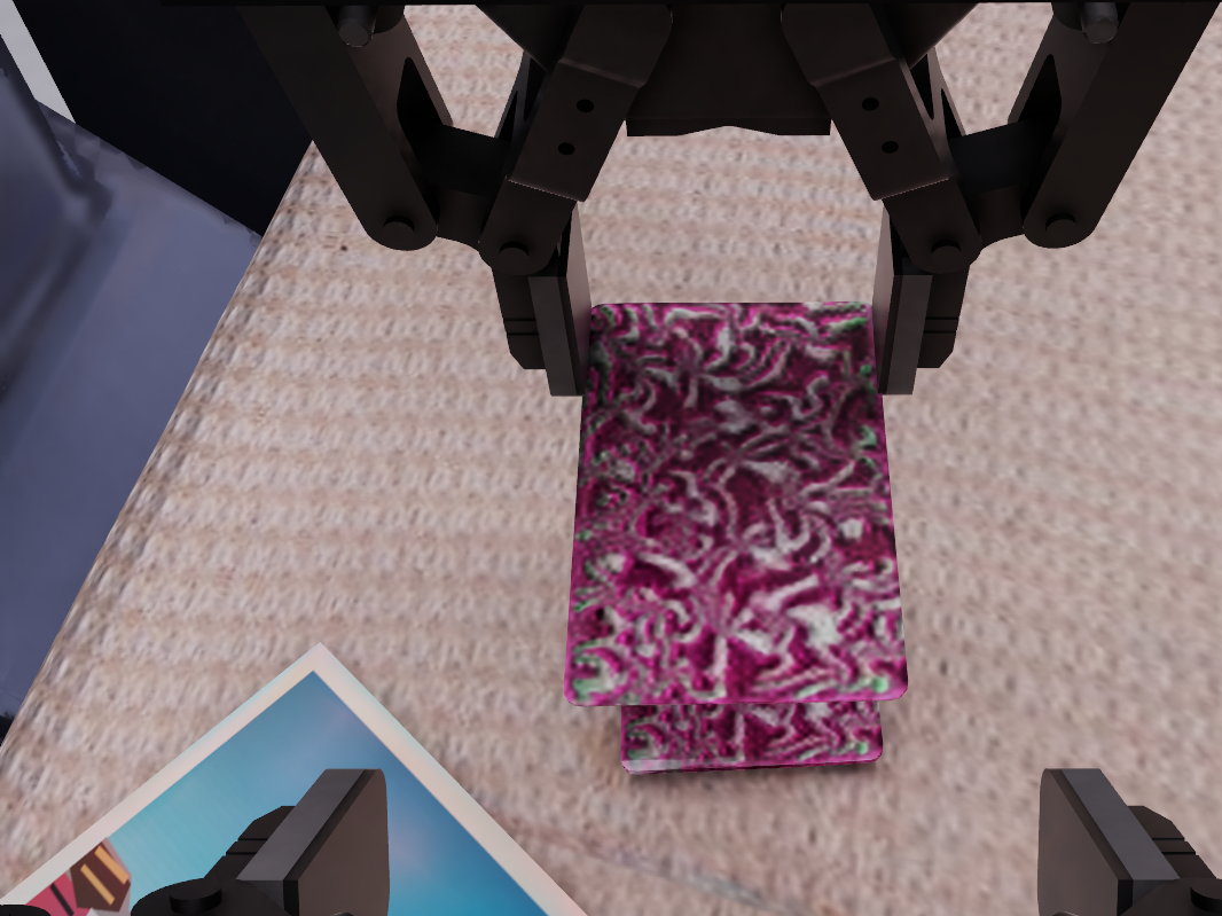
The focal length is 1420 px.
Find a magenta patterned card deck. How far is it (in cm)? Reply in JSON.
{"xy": [780, 585], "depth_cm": 24.6}
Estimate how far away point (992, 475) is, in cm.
35.4
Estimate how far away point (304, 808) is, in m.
0.167
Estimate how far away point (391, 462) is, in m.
0.357
